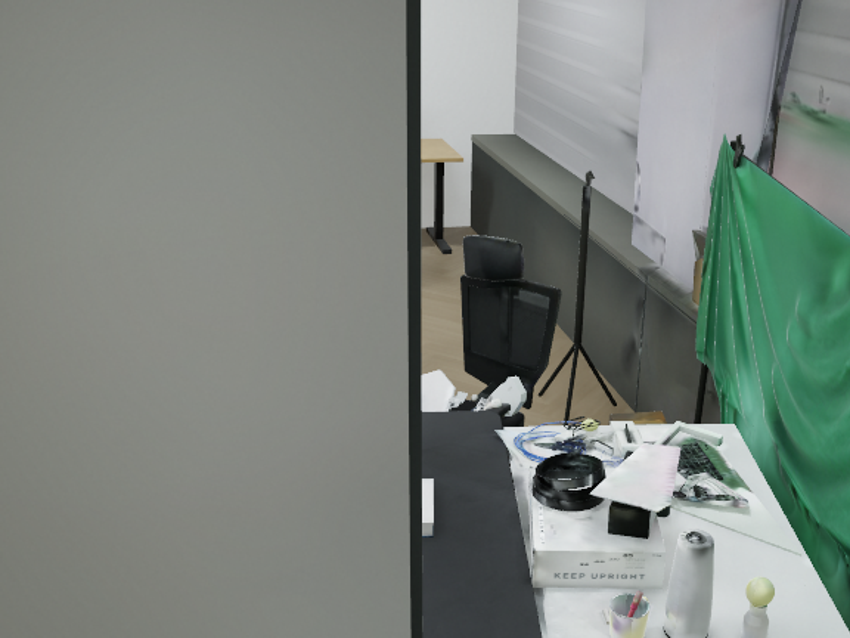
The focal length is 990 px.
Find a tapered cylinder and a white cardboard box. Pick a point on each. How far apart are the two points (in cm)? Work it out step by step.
Tapered cylinder: at (681, 592), depth ≈ 229.8 cm
White cardboard box: at (570, 550), depth ≈ 247.8 cm
Offset across the image ≈ 26.2 cm
Depth offset = 247.8 − 229.8 = 18.0 cm
Total distance = √(offset across the image² + depth offset²) = √(26.2² + 18.0²) = 31.8 cm
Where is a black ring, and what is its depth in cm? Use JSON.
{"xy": [546, 495], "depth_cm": 265.2}
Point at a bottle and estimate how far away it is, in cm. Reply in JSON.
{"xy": [754, 594], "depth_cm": 228.1}
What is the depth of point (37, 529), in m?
0.985
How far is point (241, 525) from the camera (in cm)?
105.6
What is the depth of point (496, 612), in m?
2.373
